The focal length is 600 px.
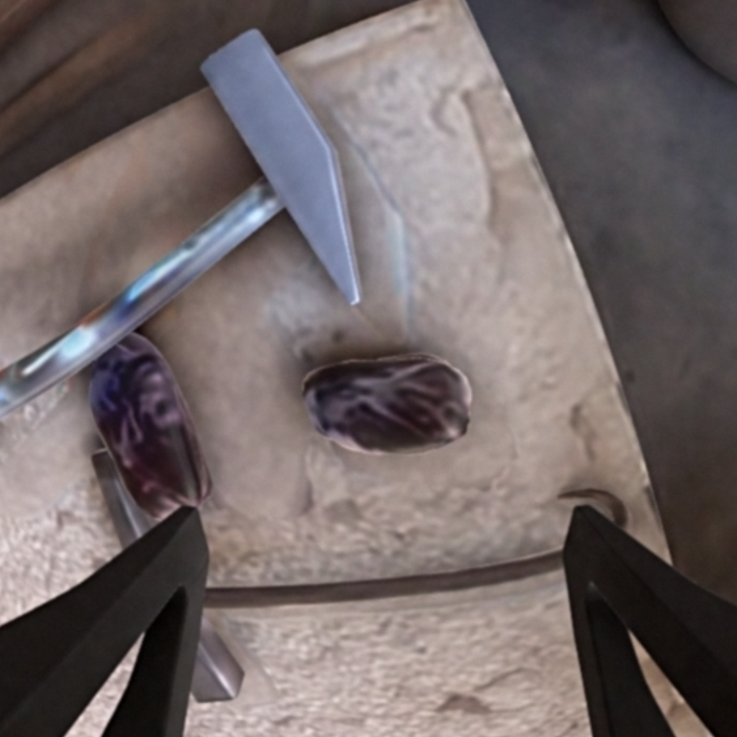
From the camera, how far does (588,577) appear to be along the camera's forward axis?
94 millimetres

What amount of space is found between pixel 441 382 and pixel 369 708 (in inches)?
6.79

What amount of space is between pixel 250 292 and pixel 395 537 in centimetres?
10.6

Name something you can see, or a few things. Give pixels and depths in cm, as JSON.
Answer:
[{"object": "metal hammer", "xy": [250, 105], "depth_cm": 15.9}]

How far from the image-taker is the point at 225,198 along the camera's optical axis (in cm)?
19.1

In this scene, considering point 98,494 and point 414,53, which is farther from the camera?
point 98,494

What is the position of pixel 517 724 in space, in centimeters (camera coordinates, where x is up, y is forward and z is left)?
(-17.8, 25.5, -6.9)

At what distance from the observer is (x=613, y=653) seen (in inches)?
3.50

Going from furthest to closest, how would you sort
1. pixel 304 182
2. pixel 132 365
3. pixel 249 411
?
pixel 249 411 > pixel 132 365 > pixel 304 182

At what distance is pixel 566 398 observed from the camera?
20.8 cm

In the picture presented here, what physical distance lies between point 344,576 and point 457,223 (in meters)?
0.142

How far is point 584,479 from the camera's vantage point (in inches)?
8.56

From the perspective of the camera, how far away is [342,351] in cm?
20.4

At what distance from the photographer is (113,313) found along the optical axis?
17.2 cm

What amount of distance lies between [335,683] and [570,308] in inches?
7.54

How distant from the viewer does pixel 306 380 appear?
0.193 m

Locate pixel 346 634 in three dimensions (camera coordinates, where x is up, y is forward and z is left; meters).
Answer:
(-0.114, 0.240, 0.010)

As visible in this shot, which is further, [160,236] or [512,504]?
[512,504]
